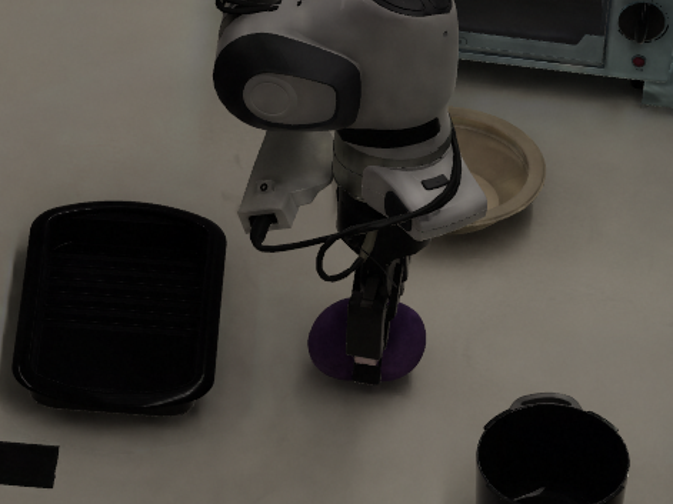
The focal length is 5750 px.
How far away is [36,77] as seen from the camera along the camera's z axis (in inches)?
185.59

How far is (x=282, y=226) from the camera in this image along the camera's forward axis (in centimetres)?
427.7

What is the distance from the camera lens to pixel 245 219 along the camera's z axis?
14.041 ft

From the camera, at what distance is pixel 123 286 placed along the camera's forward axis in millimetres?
4497

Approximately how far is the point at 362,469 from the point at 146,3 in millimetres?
620

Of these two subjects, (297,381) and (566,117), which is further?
(566,117)

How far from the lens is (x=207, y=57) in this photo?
4.751 meters

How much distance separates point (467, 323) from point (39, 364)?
34.1 centimetres

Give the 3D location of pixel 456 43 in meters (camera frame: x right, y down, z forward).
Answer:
(0.088, -0.153, 4.233)

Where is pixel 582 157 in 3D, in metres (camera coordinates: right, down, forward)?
(0.199, -0.077, 4.672)

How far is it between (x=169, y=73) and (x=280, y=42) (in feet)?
1.739

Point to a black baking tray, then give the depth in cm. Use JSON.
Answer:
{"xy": [140, 350], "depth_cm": 443.6}

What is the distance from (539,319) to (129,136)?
39.1 cm

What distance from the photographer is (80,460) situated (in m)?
4.331

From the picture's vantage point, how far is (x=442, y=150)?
14.033 feet

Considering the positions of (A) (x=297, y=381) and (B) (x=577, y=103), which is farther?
(B) (x=577, y=103)

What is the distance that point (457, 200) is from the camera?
4259 millimetres
